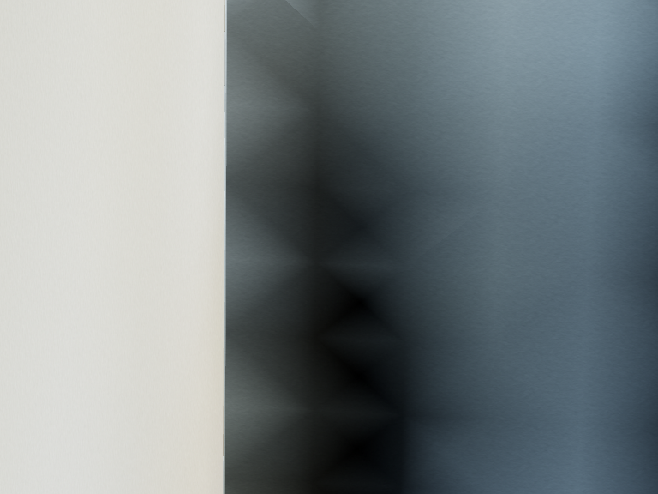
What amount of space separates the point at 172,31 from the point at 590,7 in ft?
1.556

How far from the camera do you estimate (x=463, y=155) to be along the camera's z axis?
3114 mm

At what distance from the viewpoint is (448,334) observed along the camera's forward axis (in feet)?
10.440

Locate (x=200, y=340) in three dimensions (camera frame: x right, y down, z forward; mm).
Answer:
(-112, 81, 3030)

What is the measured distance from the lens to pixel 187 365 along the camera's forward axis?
2.940 metres

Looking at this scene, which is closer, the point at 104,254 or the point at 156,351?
the point at 104,254

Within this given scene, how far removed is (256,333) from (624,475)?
0.366 metres

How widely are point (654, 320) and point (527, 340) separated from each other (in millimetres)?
118

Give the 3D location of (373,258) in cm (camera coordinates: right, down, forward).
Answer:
(4.1, 1.1, 316.0)

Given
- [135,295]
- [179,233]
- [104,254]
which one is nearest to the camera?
[104,254]

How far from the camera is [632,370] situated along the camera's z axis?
3.178 m

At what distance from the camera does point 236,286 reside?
3.183 metres

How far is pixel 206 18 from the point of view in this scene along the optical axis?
2.950 metres

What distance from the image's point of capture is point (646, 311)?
3.155 meters

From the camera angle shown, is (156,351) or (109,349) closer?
(109,349)

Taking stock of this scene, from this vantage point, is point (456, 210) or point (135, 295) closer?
point (135, 295)

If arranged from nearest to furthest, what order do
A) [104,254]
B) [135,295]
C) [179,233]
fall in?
[104,254], [135,295], [179,233]

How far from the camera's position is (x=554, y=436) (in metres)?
3.211

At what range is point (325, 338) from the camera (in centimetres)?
319.5

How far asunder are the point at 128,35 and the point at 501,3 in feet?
2.103

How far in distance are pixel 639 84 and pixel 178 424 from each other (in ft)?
1.721

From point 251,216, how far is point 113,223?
0.695m

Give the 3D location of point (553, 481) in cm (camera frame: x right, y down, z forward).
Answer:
(20.9, 21.8, 322.9)
